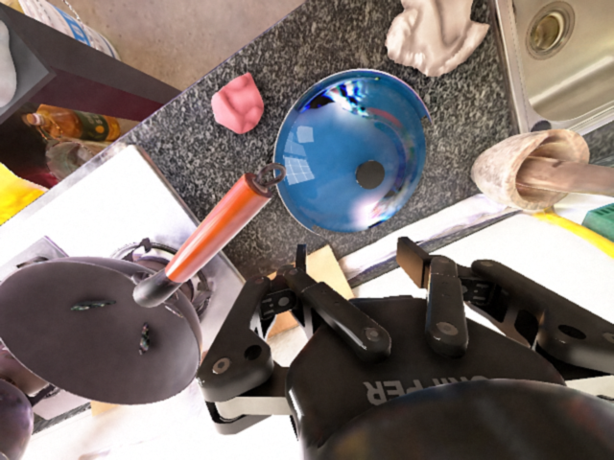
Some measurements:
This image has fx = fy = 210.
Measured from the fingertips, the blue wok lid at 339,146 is 25.0 cm away.
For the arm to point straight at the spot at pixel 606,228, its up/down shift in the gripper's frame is 2.2 cm down.
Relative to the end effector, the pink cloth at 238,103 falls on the left.
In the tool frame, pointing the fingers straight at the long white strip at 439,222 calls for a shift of 25.3 cm to the right and 7.1 cm down.
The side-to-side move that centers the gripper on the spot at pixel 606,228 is 36.2 cm to the right.
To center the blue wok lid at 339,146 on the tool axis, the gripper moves 2.1 cm to the right and 8.2 cm up.
